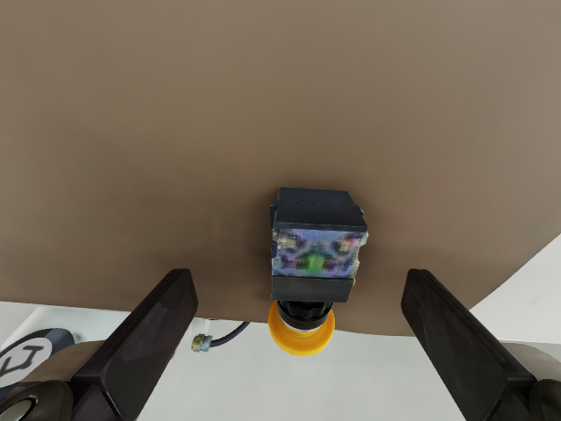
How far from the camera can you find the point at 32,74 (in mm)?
71

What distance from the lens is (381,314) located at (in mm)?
138

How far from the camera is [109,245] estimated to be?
0.11 meters

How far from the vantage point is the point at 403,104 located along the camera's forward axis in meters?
0.07

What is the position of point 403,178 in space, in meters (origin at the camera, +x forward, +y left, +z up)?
(0.080, -0.055, 0.014)

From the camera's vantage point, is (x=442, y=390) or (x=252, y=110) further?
(x=442, y=390)

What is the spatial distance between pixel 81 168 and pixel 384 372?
0.88 metres

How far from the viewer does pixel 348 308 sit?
138 mm

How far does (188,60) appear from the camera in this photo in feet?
0.21

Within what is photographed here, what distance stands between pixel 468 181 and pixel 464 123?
0.090 feet

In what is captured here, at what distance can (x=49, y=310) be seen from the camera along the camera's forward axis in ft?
0.74

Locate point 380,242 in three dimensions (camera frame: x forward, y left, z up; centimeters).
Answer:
(10.1, -5.6, -1.7)

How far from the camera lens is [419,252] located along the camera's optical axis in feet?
0.34

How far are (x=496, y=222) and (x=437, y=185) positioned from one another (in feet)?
0.14

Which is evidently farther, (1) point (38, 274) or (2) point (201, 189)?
(1) point (38, 274)

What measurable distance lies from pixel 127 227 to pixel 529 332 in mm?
315
